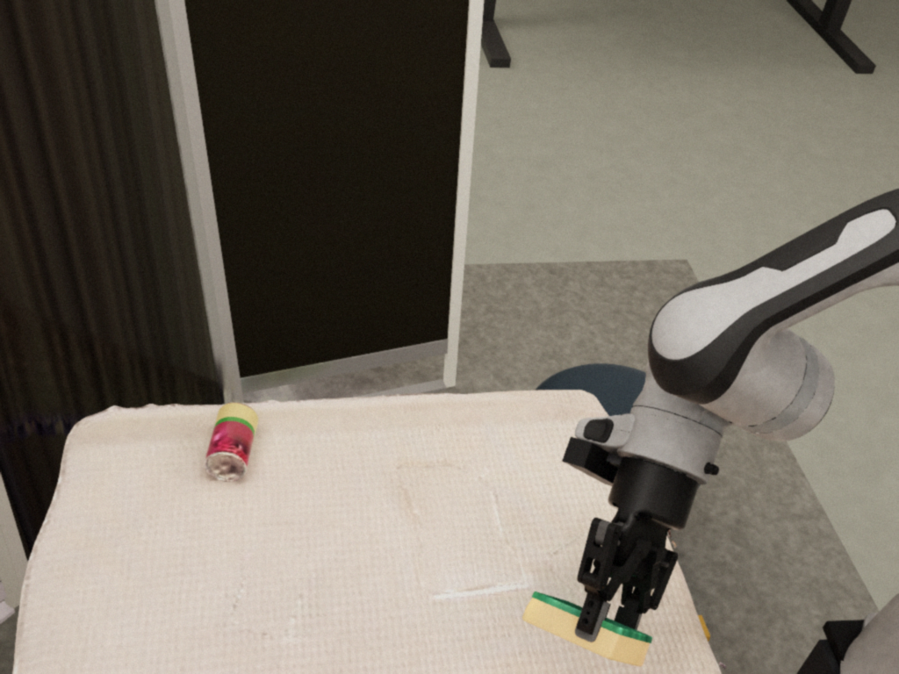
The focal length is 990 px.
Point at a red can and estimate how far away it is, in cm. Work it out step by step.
Position in the image: (230, 430)
Edge pixels: (221, 480), (243, 402)
Size in pixels = sqrt((243 - 221)**2 + (480 - 402)**2) = 81 px
Actual size ~ 10.2 cm
Depth = focal length * actual size / size in pixels = 990 * 10.2 / 81 = 124.7 cm
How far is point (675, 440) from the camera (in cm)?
89.7
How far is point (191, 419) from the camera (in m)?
1.294
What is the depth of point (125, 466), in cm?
122.6
